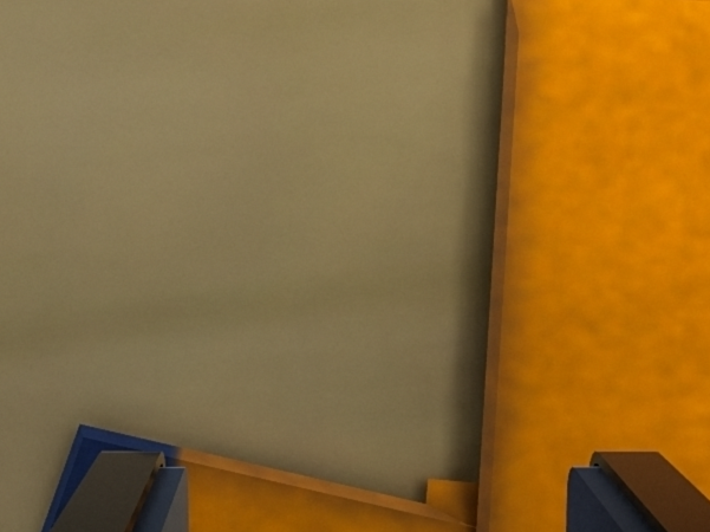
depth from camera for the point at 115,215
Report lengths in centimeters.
17.5 centimeters
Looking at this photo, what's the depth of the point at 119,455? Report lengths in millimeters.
108 millimeters
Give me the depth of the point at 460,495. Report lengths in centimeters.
17.5 centimeters
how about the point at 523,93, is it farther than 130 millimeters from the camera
yes
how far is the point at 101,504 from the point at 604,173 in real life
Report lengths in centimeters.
9.4 centimeters
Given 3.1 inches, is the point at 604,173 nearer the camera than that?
no
